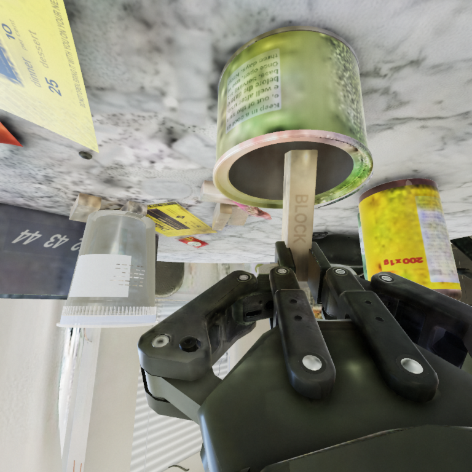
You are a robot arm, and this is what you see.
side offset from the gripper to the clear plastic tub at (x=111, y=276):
left: 185 millimetres
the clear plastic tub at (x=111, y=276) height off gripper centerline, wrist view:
down: 81 millimetres
